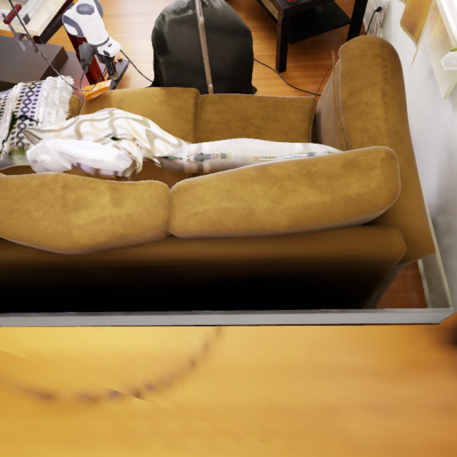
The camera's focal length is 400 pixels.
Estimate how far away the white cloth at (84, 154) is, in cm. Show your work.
Real size ≈ 35.0 cm
Edge pixels: (27, 156), (124, 154)
Size in pixels = √((124 - 27)² + (156 - 154)²) = 97 px
Depth = focal length · real size / size in pixels = 400 · 35.0 / 97 = 144.3 cm
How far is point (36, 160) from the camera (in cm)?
137.0
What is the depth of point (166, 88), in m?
1.891
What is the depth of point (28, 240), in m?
1.172
